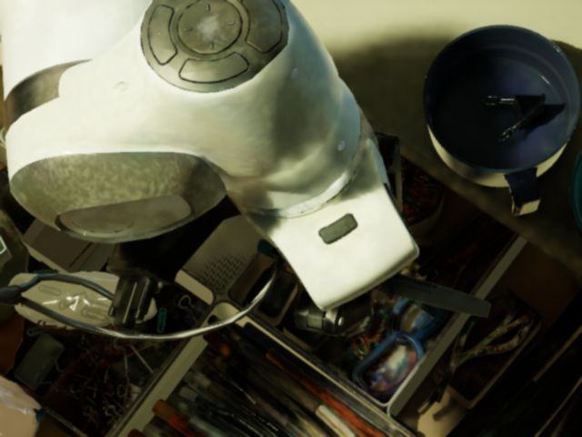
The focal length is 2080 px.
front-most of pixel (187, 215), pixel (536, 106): pixel (187, 215)
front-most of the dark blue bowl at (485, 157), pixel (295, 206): pixel (295, 206)
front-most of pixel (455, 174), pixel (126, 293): pixel (126, 293)
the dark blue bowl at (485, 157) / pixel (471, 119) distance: 0.03 meters
